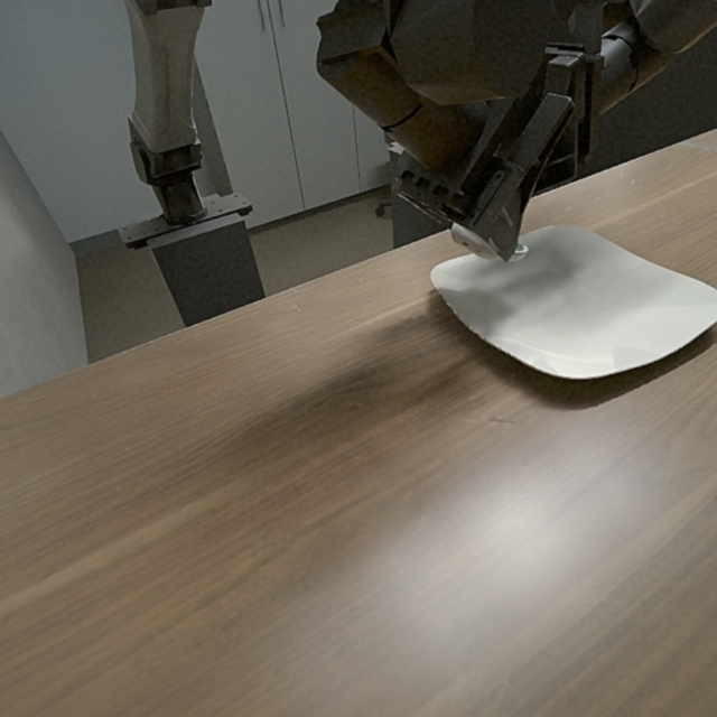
Can you tell if the white dish at (x=587, y=296) is more than 26 centimeters away from the camera? Answer yes or no.
yes
I'm wondering how far the white dish at (x=587, y=296) is from the surface at (x=676, y=483). I need it in centimetres.
around 20.6 centimeters
Could you work out the distance between the surface at (x=101, y=508) and the surface at (x=576, y=352) in centimetres?
around 38.6 centimeters
Measure the surface at (x=426, y=77) to the surface at (x=429, y=408), straight line. I need it in centimetres.
around 22.7 centimeters
How much is the distance from the surface at (x=710, y=337) to the surface at (x=648, y=670) in centimetres?
around 29.3 centimeters
Give me the range from the camera to the surface at (x=676, y=483). I need it in centimetres.
around 28.8 centimeters
Please report the distance between the lens and the surface at (x=648, y=670). I need it in centimetres.
around 21.7 centimeters
